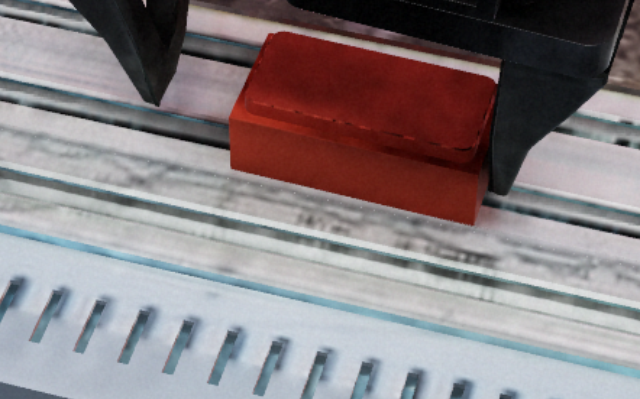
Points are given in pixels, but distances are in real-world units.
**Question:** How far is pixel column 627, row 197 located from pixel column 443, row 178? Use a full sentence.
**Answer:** The distance from pixel column 627, row 197 to pixel column 443, row 178 is 50 mm.

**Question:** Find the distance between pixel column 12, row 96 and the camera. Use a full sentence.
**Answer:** The distance from the camera to pixel column 12, row 96 is 560 mm.

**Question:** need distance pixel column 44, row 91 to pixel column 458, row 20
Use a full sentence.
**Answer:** In the real scene, pixel column 44, row 91 and pixel column 458, row 20 are separated by 154 mm, point to point.

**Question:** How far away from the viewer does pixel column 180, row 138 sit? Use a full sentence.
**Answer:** The range from the camera to pixel column 180, row 138 is 552 mm.

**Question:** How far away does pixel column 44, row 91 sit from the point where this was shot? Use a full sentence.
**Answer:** In camera coordinates, pixel column 44, row 91 has a depth of 559 mm.

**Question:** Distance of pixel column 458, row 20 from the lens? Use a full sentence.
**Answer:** The depth of pixel column 458, row 20 is 444 mm.

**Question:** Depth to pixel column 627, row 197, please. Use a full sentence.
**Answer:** In this image, the depth of pixel column 627, row 197 is roughly 528 mm.

